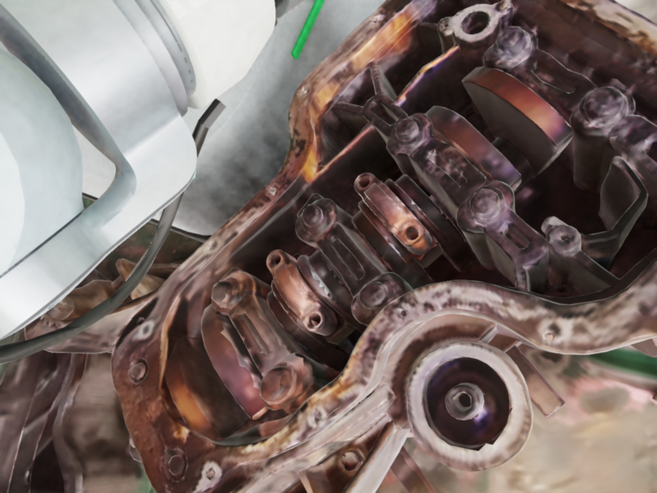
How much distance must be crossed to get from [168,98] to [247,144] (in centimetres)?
35.1

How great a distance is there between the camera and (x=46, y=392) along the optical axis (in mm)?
715

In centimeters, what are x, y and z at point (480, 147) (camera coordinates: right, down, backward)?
(9.7, -6.3, -30.6)

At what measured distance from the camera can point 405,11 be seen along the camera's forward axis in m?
0.36

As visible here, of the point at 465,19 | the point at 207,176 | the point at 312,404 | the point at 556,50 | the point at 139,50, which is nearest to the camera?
the point at 139,50

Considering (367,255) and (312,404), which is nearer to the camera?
(312,404)

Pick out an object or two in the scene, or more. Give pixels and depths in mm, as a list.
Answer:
- reddish-brown bearing cap (374, 197): 323 mm

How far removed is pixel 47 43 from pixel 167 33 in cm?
3.9

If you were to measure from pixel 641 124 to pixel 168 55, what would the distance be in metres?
0.26

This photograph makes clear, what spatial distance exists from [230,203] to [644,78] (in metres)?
0.42

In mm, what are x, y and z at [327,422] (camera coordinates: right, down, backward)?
(0, 105, -286)

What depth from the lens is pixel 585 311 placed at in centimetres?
24.9

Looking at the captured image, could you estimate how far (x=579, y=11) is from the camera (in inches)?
11.80

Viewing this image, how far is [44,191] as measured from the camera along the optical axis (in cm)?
14.8

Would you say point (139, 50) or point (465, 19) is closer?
point (139, 50)

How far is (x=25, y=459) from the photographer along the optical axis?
0.69 metres

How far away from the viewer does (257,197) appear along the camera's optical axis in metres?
0.36

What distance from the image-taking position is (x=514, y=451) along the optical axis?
0.27 meters
